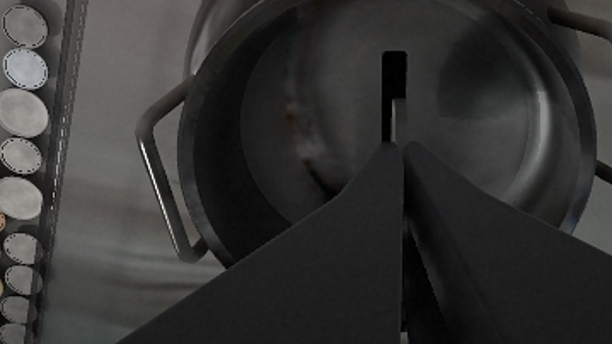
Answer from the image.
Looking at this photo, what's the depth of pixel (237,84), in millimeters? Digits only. 127
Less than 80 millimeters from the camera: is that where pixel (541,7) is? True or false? False.
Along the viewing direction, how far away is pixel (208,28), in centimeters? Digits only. 13.0
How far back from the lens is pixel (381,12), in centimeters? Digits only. 11.9
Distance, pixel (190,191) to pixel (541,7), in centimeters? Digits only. 7.6
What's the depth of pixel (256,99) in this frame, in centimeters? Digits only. 13.0
